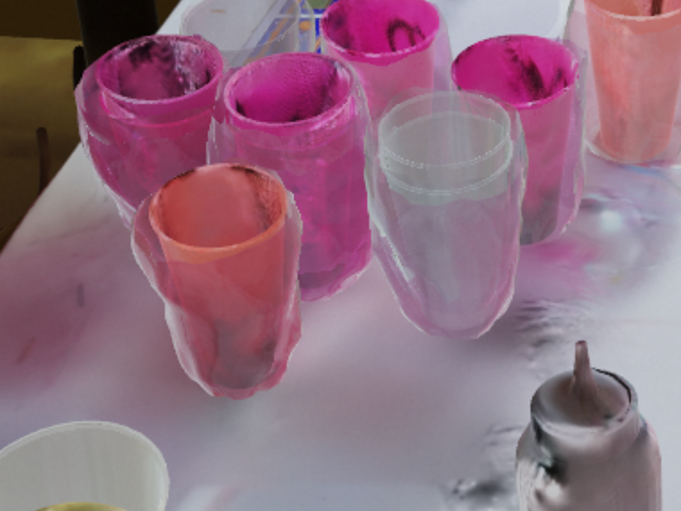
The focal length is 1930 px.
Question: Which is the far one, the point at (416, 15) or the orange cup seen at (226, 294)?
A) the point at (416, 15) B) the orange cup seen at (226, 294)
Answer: A

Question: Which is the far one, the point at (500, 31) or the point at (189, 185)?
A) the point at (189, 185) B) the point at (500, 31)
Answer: B

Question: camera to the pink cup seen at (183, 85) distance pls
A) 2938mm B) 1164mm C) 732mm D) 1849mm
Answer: B

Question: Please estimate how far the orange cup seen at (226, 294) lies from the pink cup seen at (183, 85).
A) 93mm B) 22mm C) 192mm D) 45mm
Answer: C

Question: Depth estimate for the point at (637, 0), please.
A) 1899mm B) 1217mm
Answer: B

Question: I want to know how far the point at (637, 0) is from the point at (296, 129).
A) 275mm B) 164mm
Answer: A

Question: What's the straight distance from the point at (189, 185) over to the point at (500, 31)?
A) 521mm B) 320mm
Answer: B

